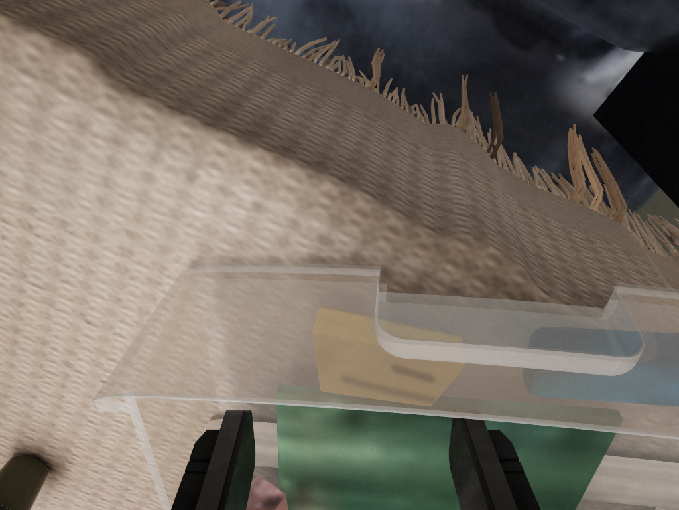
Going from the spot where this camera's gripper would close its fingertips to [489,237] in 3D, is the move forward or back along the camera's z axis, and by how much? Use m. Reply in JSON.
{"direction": "forward", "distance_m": 0.021}

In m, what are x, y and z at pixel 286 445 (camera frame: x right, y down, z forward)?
(-0.021, 0.075, 0.198)

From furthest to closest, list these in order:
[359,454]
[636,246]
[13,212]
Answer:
[636,246] > [359,454] > [13,212]

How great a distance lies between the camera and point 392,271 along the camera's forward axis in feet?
0.54

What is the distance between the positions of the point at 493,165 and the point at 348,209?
11.7cm

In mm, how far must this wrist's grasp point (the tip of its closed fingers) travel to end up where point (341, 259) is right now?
55

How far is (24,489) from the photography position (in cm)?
23.7

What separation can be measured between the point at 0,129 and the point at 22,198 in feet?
0.08

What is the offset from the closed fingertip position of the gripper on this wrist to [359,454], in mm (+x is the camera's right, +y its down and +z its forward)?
(4, 24, 49)

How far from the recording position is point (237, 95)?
0.570 feet

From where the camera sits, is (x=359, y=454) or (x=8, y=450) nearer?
(x=359, y=454)

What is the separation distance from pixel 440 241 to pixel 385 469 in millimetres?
98

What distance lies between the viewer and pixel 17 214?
0.553ft

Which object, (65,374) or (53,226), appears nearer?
(53,226)

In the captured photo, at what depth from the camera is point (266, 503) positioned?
211 millimetres

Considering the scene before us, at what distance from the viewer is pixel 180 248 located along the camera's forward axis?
169 mm

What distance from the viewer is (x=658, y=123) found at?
36.4cm

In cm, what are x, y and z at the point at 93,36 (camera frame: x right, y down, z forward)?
(-7.4, -6.6, 15.2)

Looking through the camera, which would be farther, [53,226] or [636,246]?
[636,246]

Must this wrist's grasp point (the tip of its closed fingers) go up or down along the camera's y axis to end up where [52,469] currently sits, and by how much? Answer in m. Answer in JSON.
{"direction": "down", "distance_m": 0.056}

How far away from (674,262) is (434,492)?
0.18m

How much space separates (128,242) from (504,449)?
13.3 cm

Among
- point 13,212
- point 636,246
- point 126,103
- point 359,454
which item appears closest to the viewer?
point 126,103

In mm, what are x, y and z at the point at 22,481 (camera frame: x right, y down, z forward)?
(-150, 108, 239)

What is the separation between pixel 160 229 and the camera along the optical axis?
0.17 meters

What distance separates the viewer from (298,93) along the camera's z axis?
0.20 metres
